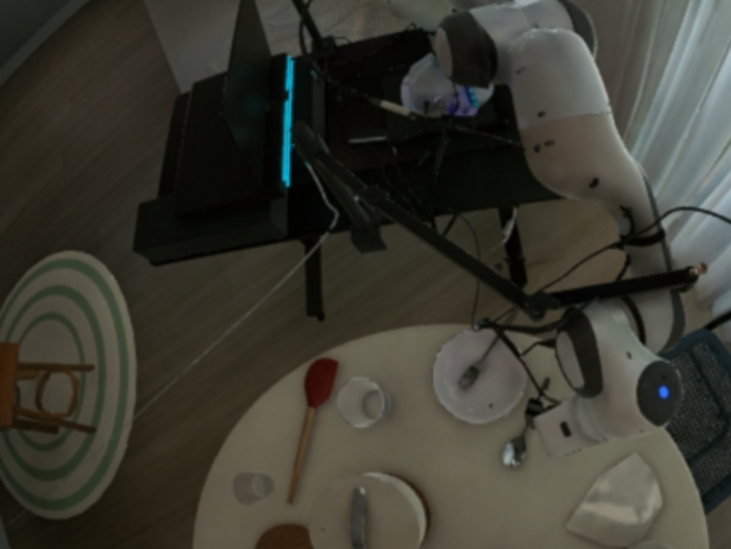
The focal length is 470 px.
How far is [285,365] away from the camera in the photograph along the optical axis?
1.84 meters

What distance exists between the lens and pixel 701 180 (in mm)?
1137

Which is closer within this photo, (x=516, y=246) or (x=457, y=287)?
(x=516, y=246)

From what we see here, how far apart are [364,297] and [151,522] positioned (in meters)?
1.41

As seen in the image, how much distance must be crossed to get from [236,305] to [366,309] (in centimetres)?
58.5

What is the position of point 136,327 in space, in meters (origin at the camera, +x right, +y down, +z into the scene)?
(-1.117, 0.255, 2.111)

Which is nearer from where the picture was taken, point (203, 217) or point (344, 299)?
point (203, 217)

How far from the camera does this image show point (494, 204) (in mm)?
1000

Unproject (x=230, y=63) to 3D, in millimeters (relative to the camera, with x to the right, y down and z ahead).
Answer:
(-251, -388, 792)

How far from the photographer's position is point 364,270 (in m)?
1.87

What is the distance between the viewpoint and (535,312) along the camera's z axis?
0.52 metres

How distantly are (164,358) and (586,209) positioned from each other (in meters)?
1.92

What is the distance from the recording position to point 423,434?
88.5 centimetres

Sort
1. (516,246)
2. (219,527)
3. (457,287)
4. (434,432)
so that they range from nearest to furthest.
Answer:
(434,432), (219,527), (516,246), (457,287)

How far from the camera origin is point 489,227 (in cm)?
178.6

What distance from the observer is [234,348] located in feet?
6.32

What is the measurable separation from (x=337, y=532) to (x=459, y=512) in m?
0.24

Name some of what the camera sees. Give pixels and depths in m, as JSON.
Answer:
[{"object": "white cookware", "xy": [366, 521], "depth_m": 0.743}]
